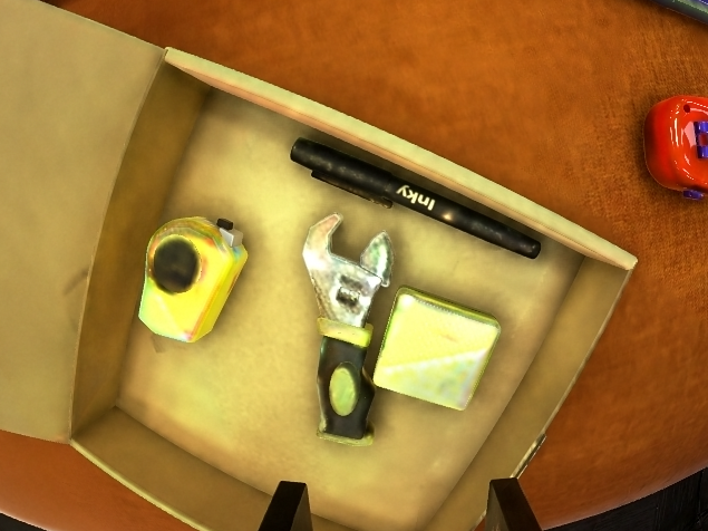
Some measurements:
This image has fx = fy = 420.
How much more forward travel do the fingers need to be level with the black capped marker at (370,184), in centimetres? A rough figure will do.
Approximately 11 cm.

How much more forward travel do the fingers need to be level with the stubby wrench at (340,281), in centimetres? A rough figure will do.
Approximately 11 cm.

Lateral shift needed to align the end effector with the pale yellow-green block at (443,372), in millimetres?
Right 21 mm.

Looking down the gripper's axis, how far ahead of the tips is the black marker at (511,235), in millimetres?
Approximately 110 mm.

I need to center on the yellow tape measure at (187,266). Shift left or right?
Left.

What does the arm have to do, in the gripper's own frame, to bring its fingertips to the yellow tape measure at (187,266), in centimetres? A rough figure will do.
Left 11 cm, up 6 cm, forward 10 cm.

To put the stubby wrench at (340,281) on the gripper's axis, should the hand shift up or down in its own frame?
Up.

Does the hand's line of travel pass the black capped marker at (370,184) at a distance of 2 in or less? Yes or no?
No.

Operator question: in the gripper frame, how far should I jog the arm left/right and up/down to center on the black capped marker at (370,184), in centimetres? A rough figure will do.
Left 1 cm, up 10 cm.

